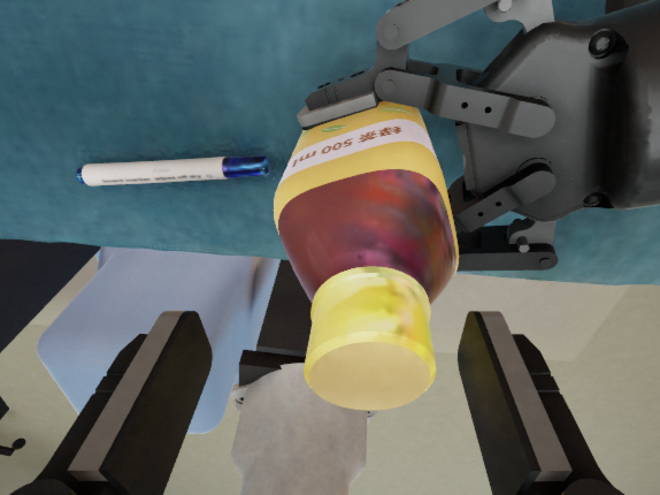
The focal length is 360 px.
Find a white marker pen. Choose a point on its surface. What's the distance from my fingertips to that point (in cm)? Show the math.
Where the fingertips would meet: at (333, 333), depth ≈ 9.4 cm
White marker pen: at (106, 173), depth ≈ 27.4 cm
Ahead = object depth − fingertip depth = 27.4 − 9.4 = 18.0 cm
Right of the fingertips ≈ -18.5 cm
Down from the fingertips ≈ -7.8 cm
Straight-line distance = √(ahead² + right² + down²) = √(18.0² + (-18.5)² + (-7.8)²) = 27.0 cm
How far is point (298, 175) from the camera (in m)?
0.121
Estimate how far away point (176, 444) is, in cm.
8.0
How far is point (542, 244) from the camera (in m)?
0.181
